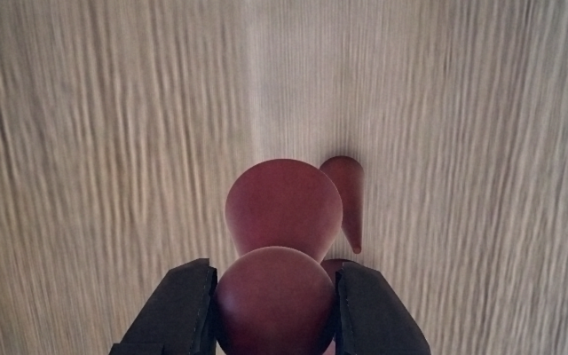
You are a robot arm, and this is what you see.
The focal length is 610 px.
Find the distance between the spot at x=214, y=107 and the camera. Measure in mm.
288
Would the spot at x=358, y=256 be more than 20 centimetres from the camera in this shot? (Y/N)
Y.
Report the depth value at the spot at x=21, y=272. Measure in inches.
12.7
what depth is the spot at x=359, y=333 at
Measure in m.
0.130
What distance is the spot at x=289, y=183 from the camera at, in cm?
18.6
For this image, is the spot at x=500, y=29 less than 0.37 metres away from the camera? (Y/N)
Y.
